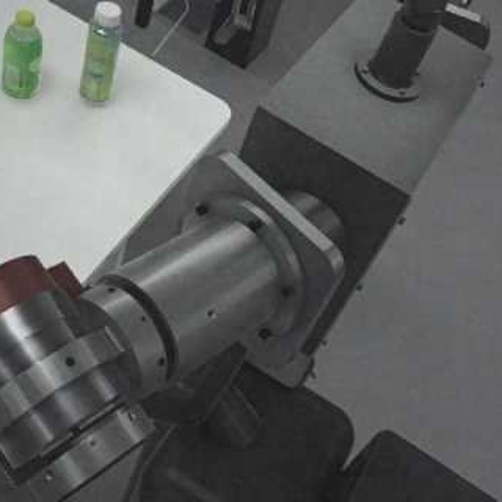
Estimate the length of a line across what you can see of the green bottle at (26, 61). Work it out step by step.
Real size ≈ 6.3 cm
Edges: (1, 60), (42, 62)
Size in pixels = √((42 - 1)² + (62 - 60)²) = 41 px
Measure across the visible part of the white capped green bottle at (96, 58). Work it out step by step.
Real size ≈ 5.6 cm
Edges: (83, 57), (117, 62)
Size in pixels = √((117 - 83)² + (62 - 57)²) = 34 px
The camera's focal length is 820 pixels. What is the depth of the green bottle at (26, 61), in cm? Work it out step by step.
Distance = focal length · real size / size in pixels = 820 · 6.3 / 41 = 126.0 cm
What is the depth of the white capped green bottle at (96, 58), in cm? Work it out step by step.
Distance = focal length · real size / size in pixels = 820 · 5.6 / 34 = 135.1 cm
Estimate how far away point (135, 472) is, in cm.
143.4
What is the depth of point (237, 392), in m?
1.025
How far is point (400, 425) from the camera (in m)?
2.164
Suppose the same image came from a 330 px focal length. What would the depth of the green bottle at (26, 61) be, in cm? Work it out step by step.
Distance = focal length · real size / size in pixels = 330 · 6.3 / 41 = 50.7 cm
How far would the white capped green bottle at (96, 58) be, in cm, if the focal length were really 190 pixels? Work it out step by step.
Distance = focal length · real size / size in pixels = 190 · 5.6 / 34 = 31.3 cm
